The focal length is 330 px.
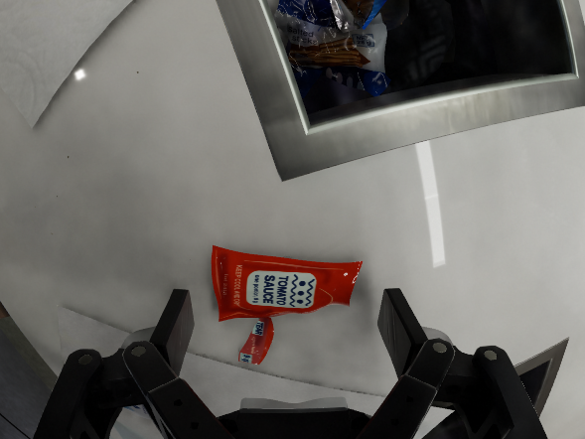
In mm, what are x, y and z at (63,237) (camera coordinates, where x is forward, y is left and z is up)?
(142, 118, -8)

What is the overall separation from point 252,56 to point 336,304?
11.9cm

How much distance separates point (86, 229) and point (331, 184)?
4.68 inches

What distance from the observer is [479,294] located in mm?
167

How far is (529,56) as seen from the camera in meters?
0.15

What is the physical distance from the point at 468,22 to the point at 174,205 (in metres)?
0.46

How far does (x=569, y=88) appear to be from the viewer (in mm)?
123

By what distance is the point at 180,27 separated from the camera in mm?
112

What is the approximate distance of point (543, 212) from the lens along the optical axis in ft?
0.49

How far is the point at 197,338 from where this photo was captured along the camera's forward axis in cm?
16.8

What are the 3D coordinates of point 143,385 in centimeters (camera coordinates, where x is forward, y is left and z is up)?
(8.1, 4.3, -4.8)

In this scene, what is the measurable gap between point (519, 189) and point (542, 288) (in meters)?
0.08

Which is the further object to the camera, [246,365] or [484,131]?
[246,365]

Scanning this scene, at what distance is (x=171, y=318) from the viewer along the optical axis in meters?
0.12

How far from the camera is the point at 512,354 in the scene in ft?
0.62

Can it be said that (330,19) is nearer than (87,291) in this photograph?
No
